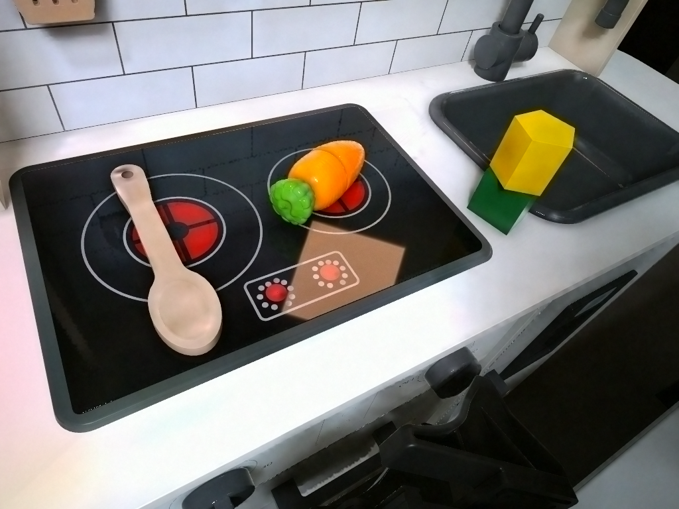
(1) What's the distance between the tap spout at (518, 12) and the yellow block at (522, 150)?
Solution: Approx. 9.0 inches
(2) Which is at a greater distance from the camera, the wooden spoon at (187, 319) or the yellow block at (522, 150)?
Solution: The yellow block
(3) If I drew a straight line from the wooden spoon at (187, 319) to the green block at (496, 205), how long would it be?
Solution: Approx. 8.8 inches
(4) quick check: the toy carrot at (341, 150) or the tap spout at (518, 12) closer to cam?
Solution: The toy carrot
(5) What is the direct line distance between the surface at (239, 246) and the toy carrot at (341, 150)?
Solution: Approx. 3.7 inches
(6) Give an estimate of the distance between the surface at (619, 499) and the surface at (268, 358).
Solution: Approx. 11.6 inches
